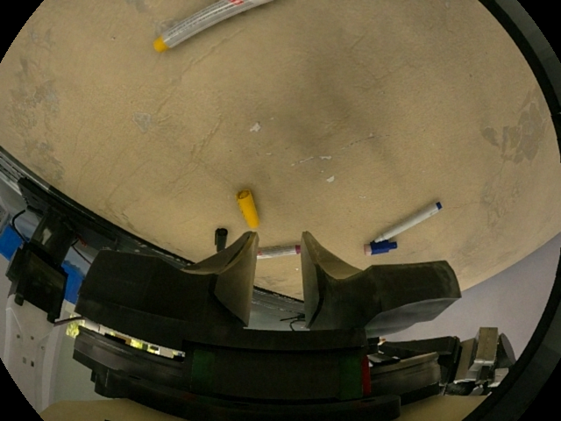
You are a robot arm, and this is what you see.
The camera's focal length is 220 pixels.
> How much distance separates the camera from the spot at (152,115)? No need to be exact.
0.12 m
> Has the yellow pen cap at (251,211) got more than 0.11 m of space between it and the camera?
yep
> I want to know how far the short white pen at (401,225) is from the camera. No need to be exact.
0.20 m
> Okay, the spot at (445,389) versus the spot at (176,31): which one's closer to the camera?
the spot at (176,31)
